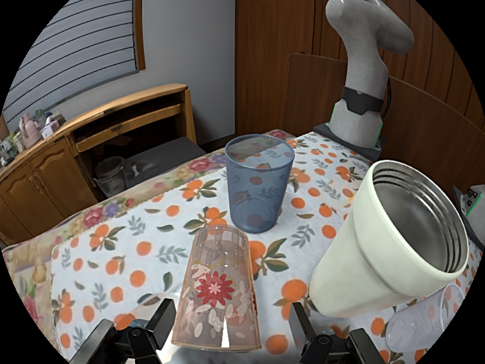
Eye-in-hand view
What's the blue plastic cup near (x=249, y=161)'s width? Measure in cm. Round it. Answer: Somewhere near 6 cm.
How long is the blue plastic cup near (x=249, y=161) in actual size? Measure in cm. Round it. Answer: 11 cm.
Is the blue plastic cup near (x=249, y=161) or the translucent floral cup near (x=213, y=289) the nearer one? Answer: That would be the translucent floral cup.
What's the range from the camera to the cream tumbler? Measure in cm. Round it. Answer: Somewhere near 8 cm.
